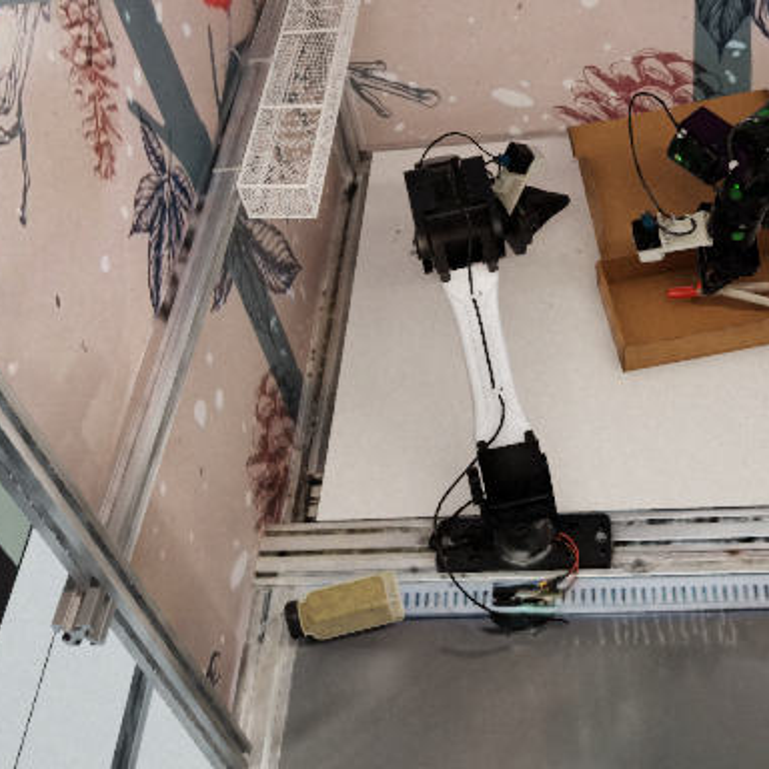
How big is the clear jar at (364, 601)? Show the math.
Physical span ≈ 11.3 cm
Endpoints: (300, 618), (400, 593)
Apparent span = √((400 - 300)² + (618 - 593)²) = 103 px
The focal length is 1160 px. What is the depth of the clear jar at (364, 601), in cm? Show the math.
Depth = focal length · physical span / apparent span = 1160 · 11.3 / 103 = 127.3 cm
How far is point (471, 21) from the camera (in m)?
1.73
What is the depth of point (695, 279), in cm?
157.8
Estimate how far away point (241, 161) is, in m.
1.29
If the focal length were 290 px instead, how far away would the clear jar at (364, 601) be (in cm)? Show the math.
Depth = focal length · physical span / apparent span = 290 · 11.3 / 103 = 31.8 cm
